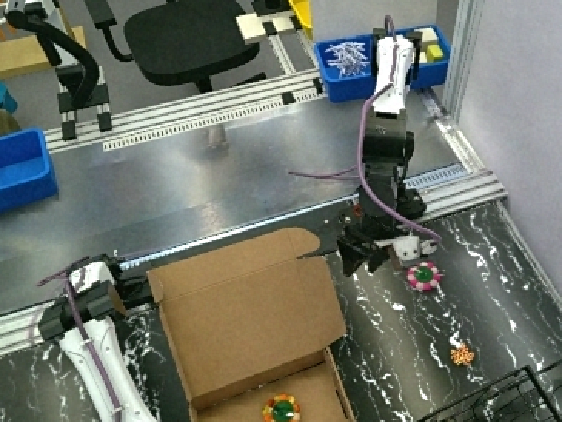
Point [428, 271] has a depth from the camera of 116.0 centimetres.
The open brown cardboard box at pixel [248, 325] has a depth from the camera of 102.4 centimetres.
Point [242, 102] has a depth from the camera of 155.7 centimetres.
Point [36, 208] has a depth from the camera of 139.6 centimetres.
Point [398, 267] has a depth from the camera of 84.1 centimetres.
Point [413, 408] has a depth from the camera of 100.8 centimetres.
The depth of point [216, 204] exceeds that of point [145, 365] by 22.2 centimetres.
